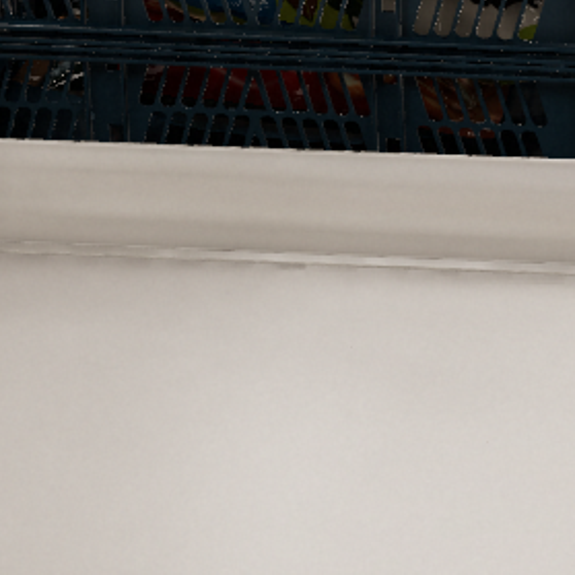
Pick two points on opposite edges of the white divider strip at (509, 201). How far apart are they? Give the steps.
Real size ≈ 4.7 cm
Opposite edges: (506, 271), (511, 156)
Size in the image = √((511 - 506)² + (271 - 156)²) = 115 px
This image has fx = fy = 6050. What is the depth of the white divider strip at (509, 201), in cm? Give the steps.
Depth = focal length · real size / size in the image = 6050 · 4.7 / 115 = 247.3 cm
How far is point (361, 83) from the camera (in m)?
2.454
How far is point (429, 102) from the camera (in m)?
2.487
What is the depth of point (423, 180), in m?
2.410
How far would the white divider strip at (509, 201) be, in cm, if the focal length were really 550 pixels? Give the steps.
Depth = focal length · real size / size in the image = 550 · 4.7 / 115 = 22.5 cm
